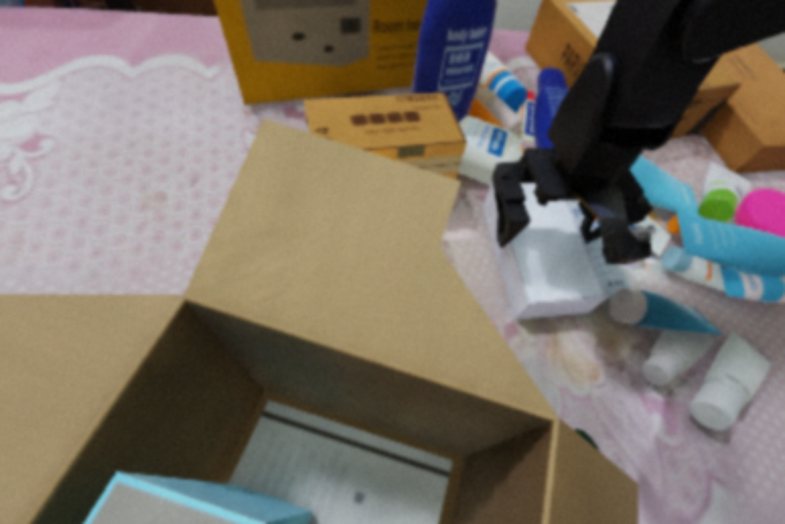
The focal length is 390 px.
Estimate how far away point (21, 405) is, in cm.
15.1
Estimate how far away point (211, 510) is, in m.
0.143
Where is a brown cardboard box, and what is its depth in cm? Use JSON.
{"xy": [749, 128], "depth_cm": 57.7}
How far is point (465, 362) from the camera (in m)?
0.192
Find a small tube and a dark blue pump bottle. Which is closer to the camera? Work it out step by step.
Small tube: at (751, 283), depth ≈ 48.0 cm
Dark blue pump bottle: at (455, 47), depth ≈ 43.3 cm
Depths: 43.3 < 48.0
Closer to the camera: dark blue pump bottle
